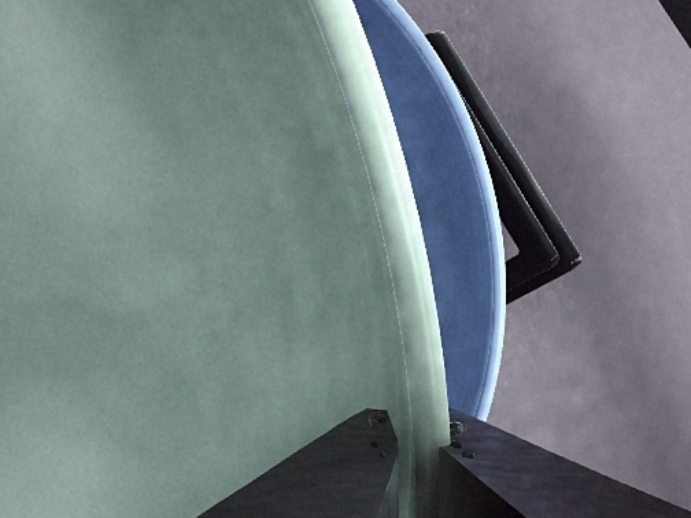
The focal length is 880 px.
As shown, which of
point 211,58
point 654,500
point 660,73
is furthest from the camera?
point 660,73

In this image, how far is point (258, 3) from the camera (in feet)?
0.290

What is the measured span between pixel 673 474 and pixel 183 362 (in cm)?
41.8

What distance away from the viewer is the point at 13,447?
12.7cm

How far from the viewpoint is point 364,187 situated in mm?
82

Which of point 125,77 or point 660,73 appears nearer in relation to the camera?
point 125,77

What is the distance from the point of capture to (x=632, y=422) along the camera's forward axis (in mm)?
464

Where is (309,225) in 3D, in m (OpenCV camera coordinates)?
(-0.004, -0.004, 0.095)

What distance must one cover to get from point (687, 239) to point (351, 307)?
0.518m

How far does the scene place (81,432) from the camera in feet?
0.395

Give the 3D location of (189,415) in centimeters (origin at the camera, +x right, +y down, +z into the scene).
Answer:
(-2.0, 2.0, 11.1)

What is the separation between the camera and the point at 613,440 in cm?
45.1

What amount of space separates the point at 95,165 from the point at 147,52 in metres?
0.016

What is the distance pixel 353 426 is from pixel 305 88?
0.034m

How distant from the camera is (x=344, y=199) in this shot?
0.286 ft

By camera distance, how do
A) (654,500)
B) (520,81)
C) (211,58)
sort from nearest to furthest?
(654,500) → (211,58) → (520,81)

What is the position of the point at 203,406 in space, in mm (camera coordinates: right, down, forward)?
(-18, 18, 109)

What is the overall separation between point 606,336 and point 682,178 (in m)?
0.163

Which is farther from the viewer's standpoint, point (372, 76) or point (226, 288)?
point (226, 288)

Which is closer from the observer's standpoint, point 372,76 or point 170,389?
point 372,76

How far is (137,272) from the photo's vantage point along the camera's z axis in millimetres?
109

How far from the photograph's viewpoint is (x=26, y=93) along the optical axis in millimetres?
111

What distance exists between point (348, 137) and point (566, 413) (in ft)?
1.265
